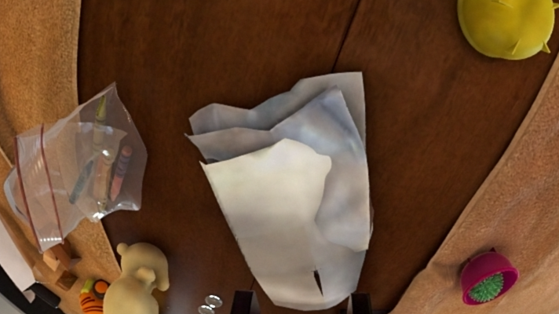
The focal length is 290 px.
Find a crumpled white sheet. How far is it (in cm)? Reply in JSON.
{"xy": [304, 180], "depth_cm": 17.1}
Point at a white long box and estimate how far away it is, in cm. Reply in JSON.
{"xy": [8, 243], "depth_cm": 20.2}
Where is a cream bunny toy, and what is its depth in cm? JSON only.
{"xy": [122, 300], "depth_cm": 16.1}
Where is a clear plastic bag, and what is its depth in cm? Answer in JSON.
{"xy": [90, 166], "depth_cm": 15.9}
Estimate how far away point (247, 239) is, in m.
0.182
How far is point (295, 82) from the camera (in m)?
0.163
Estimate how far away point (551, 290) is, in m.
0.294
